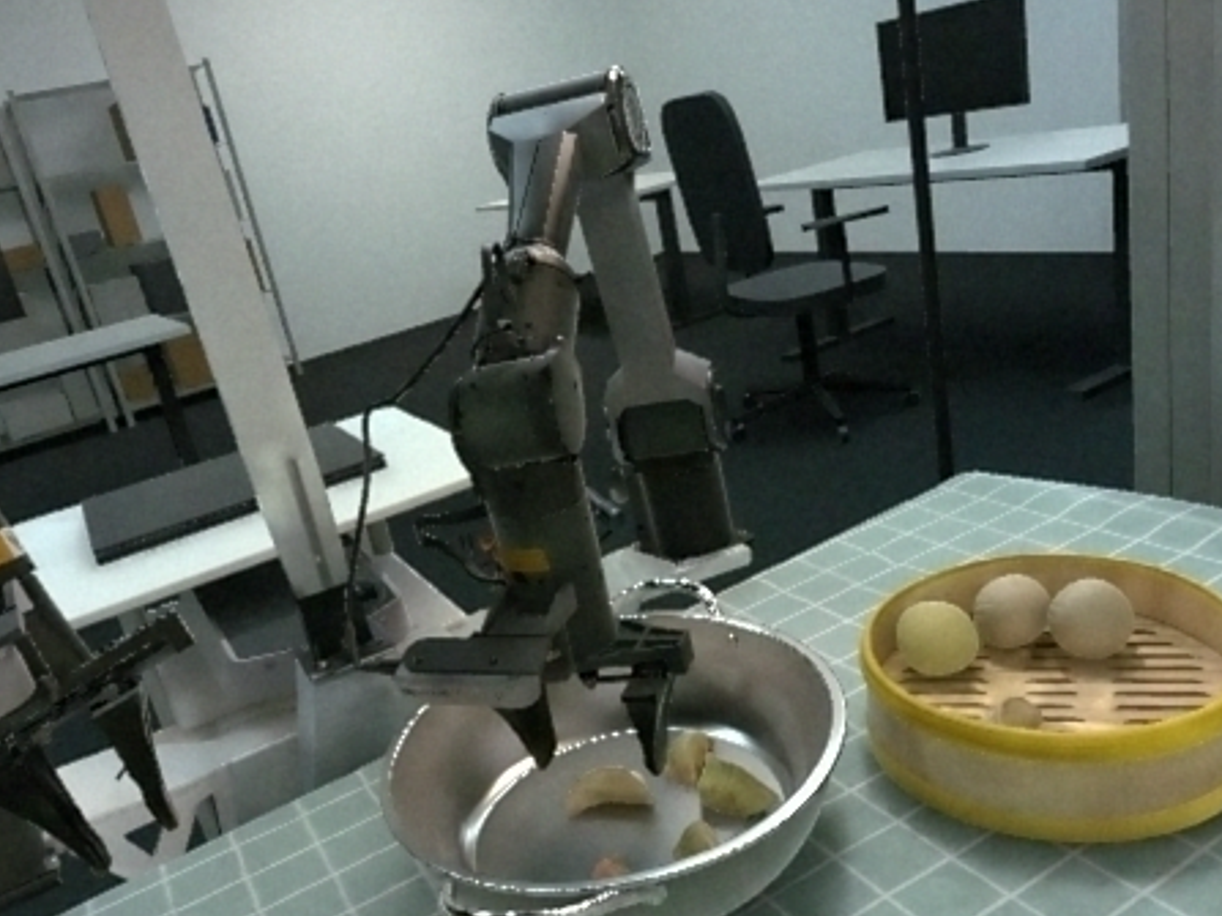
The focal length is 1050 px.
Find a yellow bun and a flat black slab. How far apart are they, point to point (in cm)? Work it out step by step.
Yellow bun: pixel (925, 630), depth ≈ 67.0 cm
Flat black slab: pixel (206, 509), depth ≈ 112.0 cm
Difference in the image plane ≈ 62.1 cm
Depth difference = 112.0 - 67.0 = 45.0 cm
Straight-line distance = √(difference in the image plane² + depth difference²) = √(62.1² + 45.0²) = 76.7 cm
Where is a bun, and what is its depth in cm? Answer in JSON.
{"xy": [1023, 619], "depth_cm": 66.9}
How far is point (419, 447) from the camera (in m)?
1.25
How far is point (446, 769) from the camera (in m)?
0.69
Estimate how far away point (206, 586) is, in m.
1.13
